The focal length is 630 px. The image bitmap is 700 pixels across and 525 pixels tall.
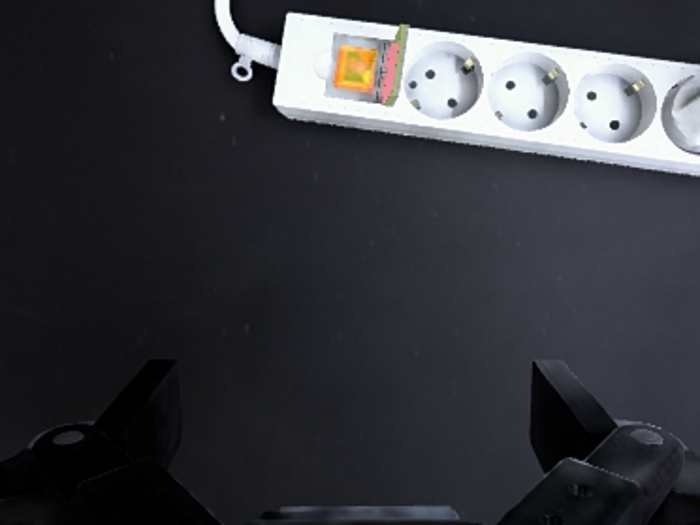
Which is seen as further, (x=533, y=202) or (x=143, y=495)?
(x=533, y=202)

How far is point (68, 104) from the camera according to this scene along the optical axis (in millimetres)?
365

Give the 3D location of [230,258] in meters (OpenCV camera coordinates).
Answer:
(-0.067, -0.003, 0.361)

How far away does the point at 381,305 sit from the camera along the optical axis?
1.164ft

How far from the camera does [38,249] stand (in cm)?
37.0

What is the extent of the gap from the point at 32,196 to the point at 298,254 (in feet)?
0.524

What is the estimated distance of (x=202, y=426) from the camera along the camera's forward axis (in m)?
0.366

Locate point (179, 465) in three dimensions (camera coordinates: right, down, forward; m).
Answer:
(-0.096, 0.113, 0.367)

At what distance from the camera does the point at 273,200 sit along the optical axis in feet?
1.173

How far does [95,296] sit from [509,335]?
0.771 feet

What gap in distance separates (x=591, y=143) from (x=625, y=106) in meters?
0.036

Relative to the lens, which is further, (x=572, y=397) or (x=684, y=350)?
(x=684, y=350)

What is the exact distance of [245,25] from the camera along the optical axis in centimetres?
35.5

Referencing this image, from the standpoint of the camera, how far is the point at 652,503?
0.318ft

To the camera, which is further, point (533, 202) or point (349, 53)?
point (533, 202)

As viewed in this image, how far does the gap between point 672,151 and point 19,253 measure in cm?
35.7

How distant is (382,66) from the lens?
0.316 metres
